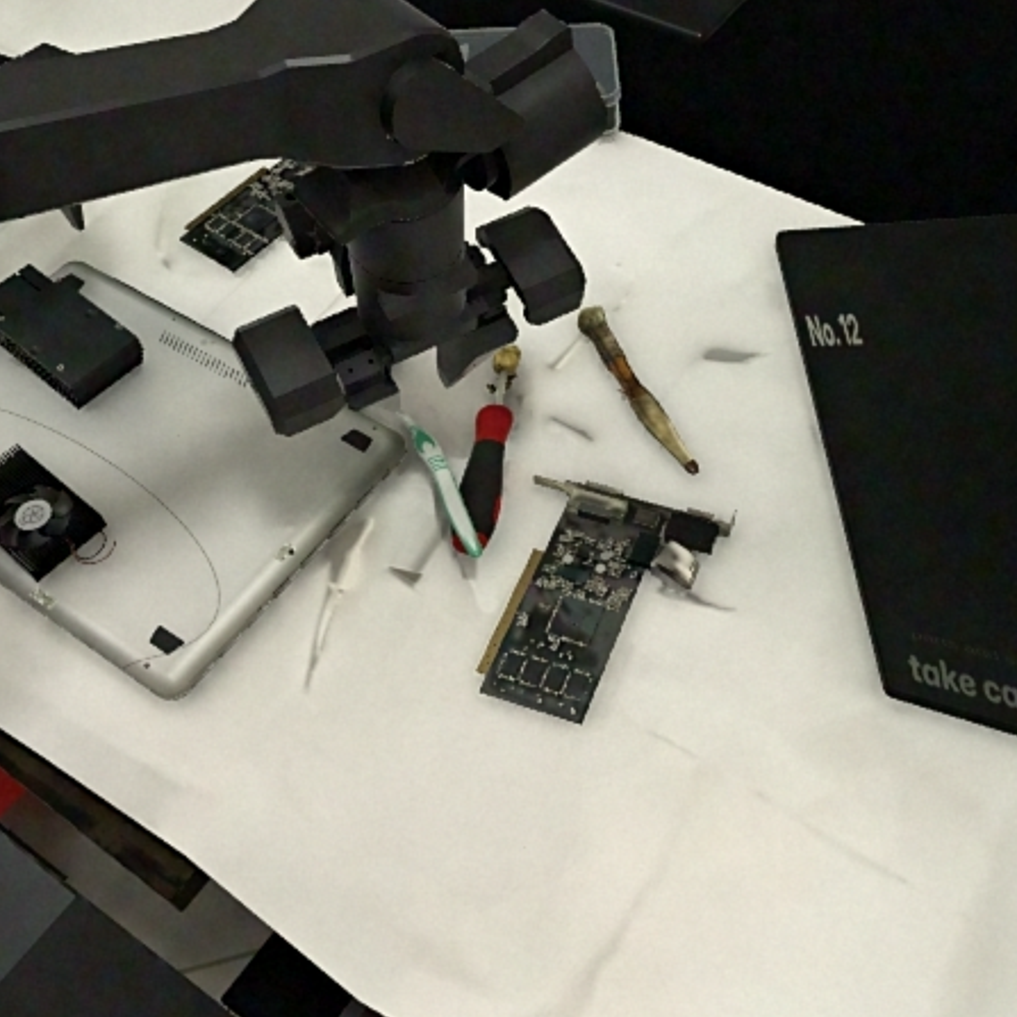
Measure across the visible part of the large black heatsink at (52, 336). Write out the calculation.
True size ≈ 6.2 cm
Endpoints: (27, 367), (84, 298)
Apparent size = √((84 - 27)² + (367 - 298)²) = 89 px
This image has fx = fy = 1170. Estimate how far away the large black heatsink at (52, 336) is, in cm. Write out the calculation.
Depth = focal length · true size / apparent size = 1170 · 6.2 / 89 = 81.5 cm
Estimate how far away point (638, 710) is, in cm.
67.5
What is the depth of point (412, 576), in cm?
73.3
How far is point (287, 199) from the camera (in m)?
0.604
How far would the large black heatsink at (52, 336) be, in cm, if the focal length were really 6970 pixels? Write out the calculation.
Depth = focal length · true size / apparent size = 6970 · 6.2 / 89 = 485.6 cm
